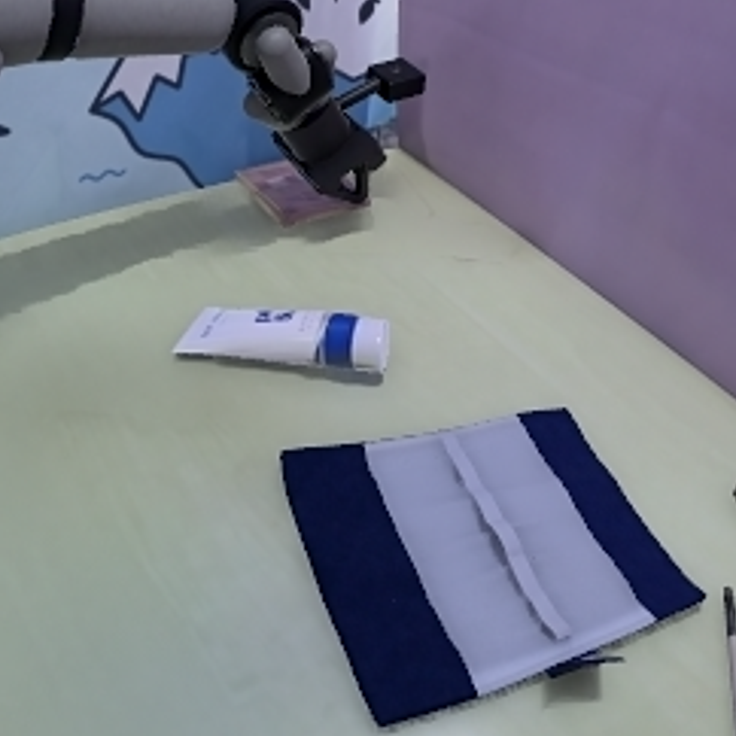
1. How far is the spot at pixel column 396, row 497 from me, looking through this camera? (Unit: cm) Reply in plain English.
Somewhere near 46.2 centimetres.
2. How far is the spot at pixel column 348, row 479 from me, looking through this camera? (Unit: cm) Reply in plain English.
Somewhere near 45.9 centimetres.
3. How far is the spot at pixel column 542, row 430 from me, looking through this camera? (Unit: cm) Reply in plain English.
Somewhere near 51.2 centimetres.
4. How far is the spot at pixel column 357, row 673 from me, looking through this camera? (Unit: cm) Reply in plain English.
Somewhere near 36.6 centimetres.
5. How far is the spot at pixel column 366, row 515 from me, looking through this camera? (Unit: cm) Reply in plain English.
Somewhere near 44.0 centimetres.
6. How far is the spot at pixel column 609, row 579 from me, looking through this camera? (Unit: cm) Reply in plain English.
Somewhere near 42.1 centimetres.
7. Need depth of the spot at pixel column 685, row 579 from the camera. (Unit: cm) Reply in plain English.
42.0 centimetres, roughly.
